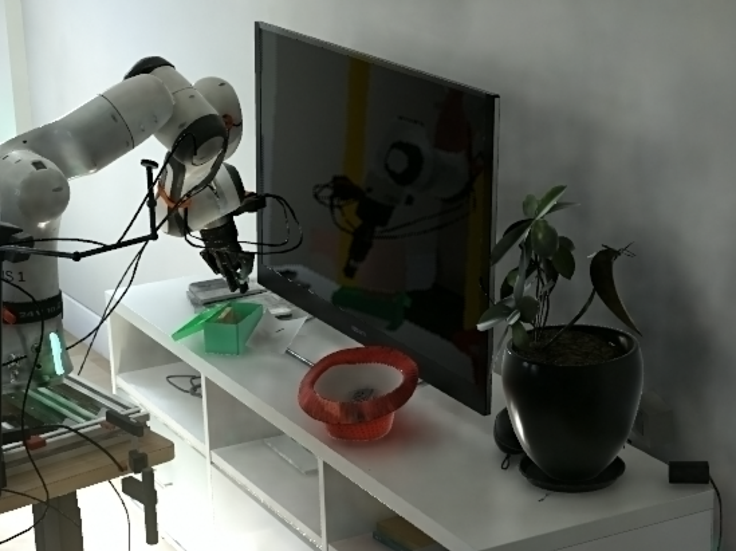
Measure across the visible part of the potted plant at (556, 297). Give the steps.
True span ≈ 49.1 cm
Edge pixels: (546, 193), (574, 481)
Apparent span = √((574 − 546)² + (481 − 193)²) = 289 px
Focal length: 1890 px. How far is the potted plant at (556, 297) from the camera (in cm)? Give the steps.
Distance = focal length × true span / apparent span = 1890 × 49.1 / 289 = 321.1 cm
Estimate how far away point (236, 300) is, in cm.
410.6
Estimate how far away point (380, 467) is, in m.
3.237
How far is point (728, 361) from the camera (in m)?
3.111
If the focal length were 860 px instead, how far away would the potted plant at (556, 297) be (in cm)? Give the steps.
Distance = focal length × true span / apparent span = 860 × 49.1 / 289 = 146.1 cm
